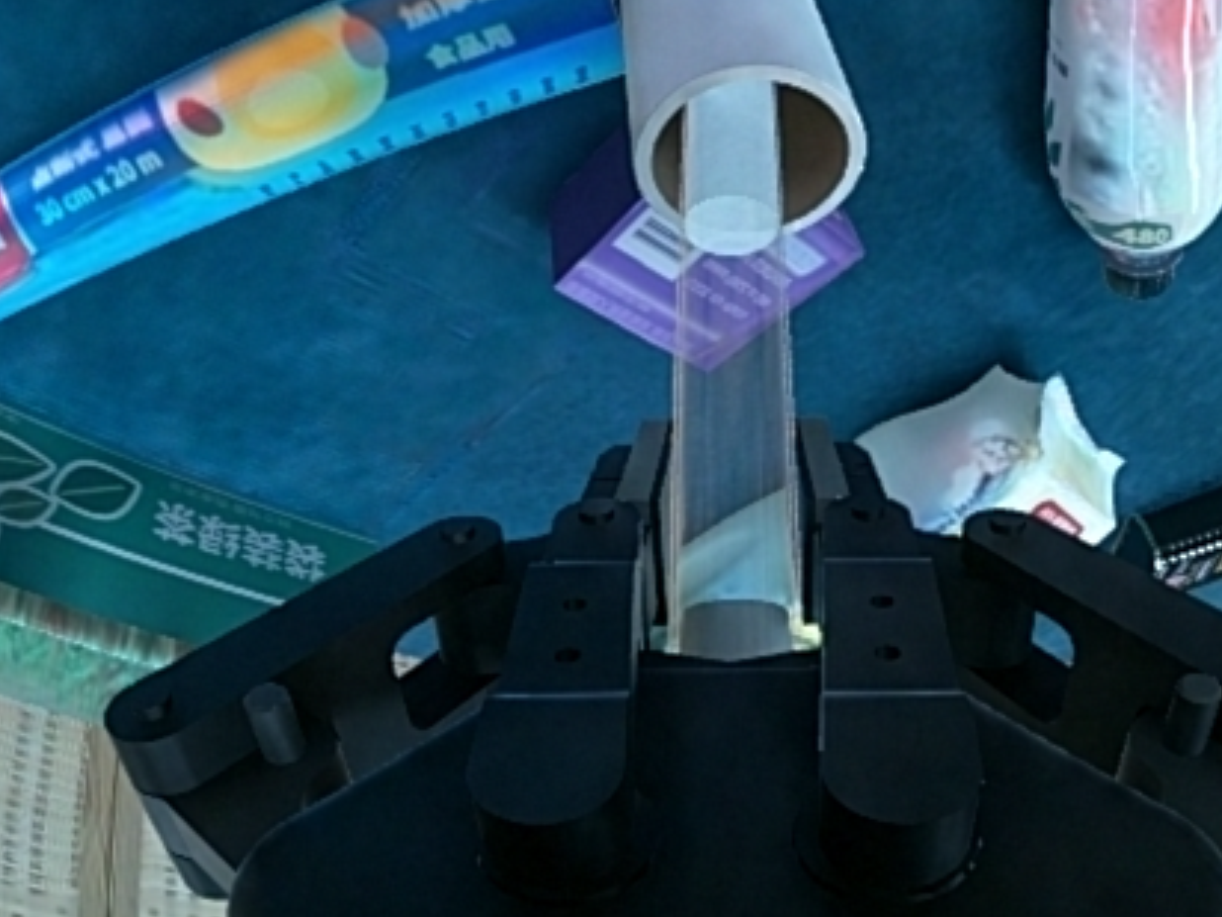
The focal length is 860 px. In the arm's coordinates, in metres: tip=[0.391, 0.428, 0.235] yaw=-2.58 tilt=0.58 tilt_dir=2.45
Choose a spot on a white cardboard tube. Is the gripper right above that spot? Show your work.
White cardboard tube: at (704, 13)
Where the gripper would land: (636, 77)
Gap right in the picture: about 0.009 m
Gap up in the picture: about 0.057 m
Picture right, in the arm's axes = (cos(yaw), sin(yaw)) = (cos(-2.58), sin(-2.58)) = (-0.846, -0.533)
Picture up, in the arm's axes = (-sin(yaw), cos(yaw)) = (0.533, -0.846)
Move = gap right * picture right + gap up * picture up = 0.009 * (-0.846, -0.533) + 0.057 * (0.533, -0.846) = (0.023, -0.053) m
New position = tip + move = (0.391, 0.428) + (0.023, -0.053) = (0.414, 0.375) m
Length of the move = sqrt(0.023^2 + (-0.053)^2) = 0.058 m
Lined up (within 0.02 m)? 0.058 >= 0.02, so no
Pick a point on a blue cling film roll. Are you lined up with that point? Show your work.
Blue cling film roll: at (179, 152)
Where the gripper would land: (636, 77)
Gap right in the picture: about -0.126 m
Gap up in the picture: about 0.029 m, after correcting for the viewing angle (in raw pixels, the point is below the landing spot)
Picture right, in the arm's axes = (cos(yaw), sin(yaw)) = (cos(-2.58), sin(-2.58)) = (-0.846, -0.533)
Picture up, in the arm's axes = (-sin(yaw), cos(yaw)) = (0.533, -0.846)
Move = gap right * picture right + gap up * picture up = -0.126 * (-0.846, -0.533) + 0.029 * (0.533, -0.846) = (0.122, 0.043) m
New position = tip + move = (0.391, 0.428) + (0.122, 0.043) = (0.513, 0.471) m
Length of the move = sqrt(0.122^2 + 0.043^2) = 0.129 m
Lined up (within 0.02 m)? 0.129 >= 0.02, so no
